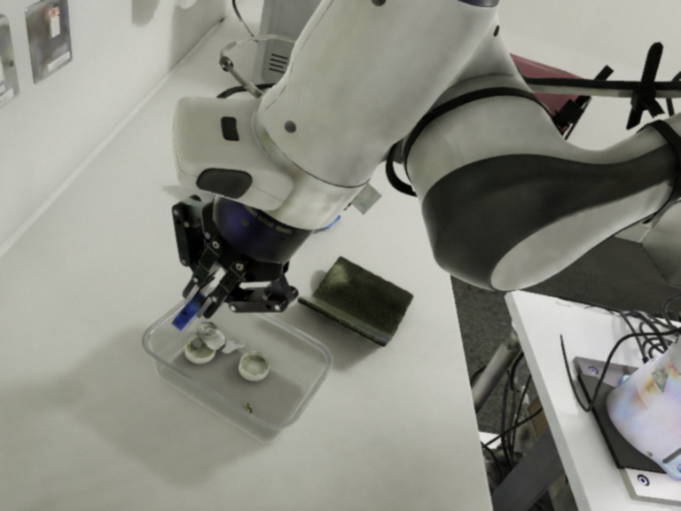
The scene depth at the blue bottle cap at (183,319) is 18.1 in.
The spot at pixel (325,472) is at a depth of 19.3 in.
The image puts the spot at pixel (629,179) at a depth of 10.8 in.
The white cap at (258,369) lies at roughly 21.9 in from the camera.
From the lens, the spot at pixel (625,326) is about 41.4 in away.
The spot at pixel (104,51) sits 29.6 in from the camera.
Comparing the spot at pixel (641,481) with the spot at pixel (496,408), the object at greater depth is the spot at pixel (496,408).
From where the picture was taken, the spot at pixel (253,456) is about 19.0 in away.
